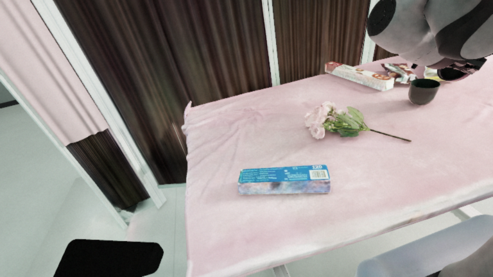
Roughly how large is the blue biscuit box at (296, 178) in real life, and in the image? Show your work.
Actual span ≈ 21.1 cm
Edge pixels: (238, 180), (330, 178)
Span in pixels = √((330 - 238)² + (180 - 178)²) = 92 px
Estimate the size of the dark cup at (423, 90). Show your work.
Actual span ≈ 9.4 cm
Edge pixels: (420, 105), (426, 78)
Span in pixels = √((426 - 420)² + (105 - 78)²) = 28 px
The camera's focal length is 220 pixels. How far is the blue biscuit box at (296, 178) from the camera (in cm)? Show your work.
Depth = focal length · actual span / span in pixels = 220 · 21.1 / 92 = 50.5 cm
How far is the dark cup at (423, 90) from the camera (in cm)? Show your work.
Depth = focal length · actual span / span in pixels = 220 · 9.4 / 28 = 73.9 cm
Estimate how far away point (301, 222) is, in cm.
47.0
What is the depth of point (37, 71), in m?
0.876
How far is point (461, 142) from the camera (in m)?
0.577
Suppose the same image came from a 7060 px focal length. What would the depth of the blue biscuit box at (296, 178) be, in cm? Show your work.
Depth = focal length · actual span / span in pixels = 7060 · 21.1 / 92 = 1619.2 cm
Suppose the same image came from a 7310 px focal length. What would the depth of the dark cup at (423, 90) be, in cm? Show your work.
Depth = focal length · actual span / span in pixels = 7310 · 9.4 / 28 = 2454.1 cm
